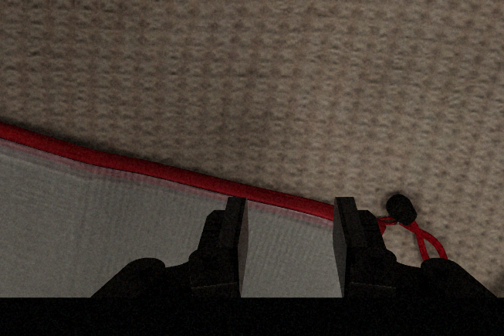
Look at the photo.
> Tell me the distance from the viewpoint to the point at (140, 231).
0.308 metres
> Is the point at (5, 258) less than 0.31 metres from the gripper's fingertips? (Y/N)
Y
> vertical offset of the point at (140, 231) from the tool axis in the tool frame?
0.054 metres down
